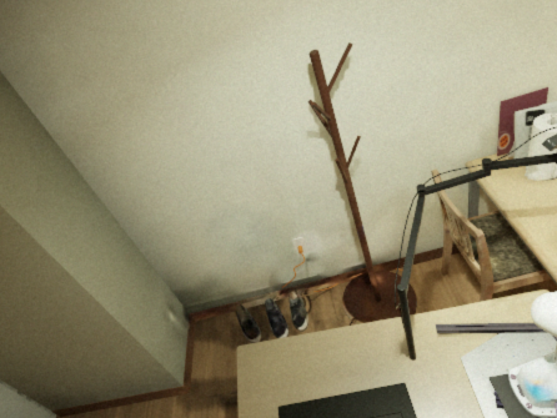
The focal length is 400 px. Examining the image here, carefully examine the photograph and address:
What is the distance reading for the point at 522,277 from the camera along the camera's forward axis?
2.06 meters

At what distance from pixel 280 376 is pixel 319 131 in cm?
111.0

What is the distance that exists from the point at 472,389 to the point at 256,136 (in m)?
1.31

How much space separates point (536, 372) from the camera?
128.5 centimetres

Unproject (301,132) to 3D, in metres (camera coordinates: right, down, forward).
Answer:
(0.112, -0.378, 1.954)

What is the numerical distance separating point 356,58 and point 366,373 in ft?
4.19

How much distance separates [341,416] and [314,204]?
3.794ft

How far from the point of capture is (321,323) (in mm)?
2650

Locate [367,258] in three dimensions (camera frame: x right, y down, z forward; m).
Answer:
(0.505, 0.278, 2.348)

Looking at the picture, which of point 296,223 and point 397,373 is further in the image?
point 296,223

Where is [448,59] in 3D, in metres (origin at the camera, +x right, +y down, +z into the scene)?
(0.754, -0.670, 1.800)

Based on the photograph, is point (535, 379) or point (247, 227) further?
point (247, 227)

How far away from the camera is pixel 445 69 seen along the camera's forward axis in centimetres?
183.1

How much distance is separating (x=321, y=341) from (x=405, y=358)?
1.039 feet

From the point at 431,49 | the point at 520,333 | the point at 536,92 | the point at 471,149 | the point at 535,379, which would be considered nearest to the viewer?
the point at 535,379

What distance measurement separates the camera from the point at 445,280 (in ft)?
8.66

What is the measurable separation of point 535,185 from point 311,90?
116.3 cm

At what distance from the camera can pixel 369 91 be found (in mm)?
1853

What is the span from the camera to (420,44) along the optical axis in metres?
1.73

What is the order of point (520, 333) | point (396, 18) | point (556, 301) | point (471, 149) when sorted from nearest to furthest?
point (556, 301), point (520, 333), point (396, 18), point (471, 149)

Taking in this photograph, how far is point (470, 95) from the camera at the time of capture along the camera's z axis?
1943mm

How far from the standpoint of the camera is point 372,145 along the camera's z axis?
2.06m

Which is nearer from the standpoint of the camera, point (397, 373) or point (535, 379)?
point (535, 379)
